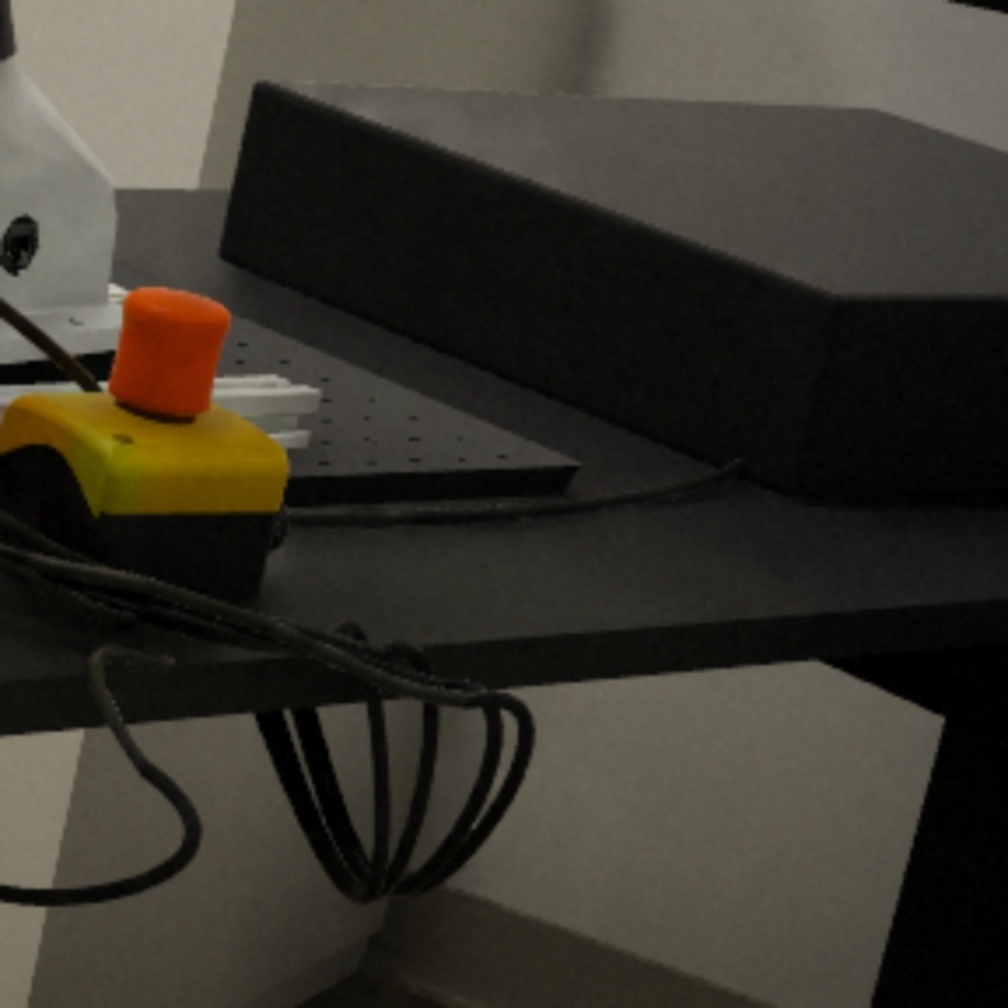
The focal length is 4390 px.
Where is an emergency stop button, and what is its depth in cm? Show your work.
Position in the image: (152, 344)
Edge pixels: (156, 412), (181, 290)
Span in the image = √((181 − 156)² + (412 − 290)²) = 125 px
True span ≈ 4.4 cm
Distance = focal length × true span / span in the image = 4390 × 4.4 / 125 = 154.5 cm
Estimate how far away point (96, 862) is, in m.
3.12
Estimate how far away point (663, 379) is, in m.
1.89
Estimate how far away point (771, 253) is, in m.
1.89
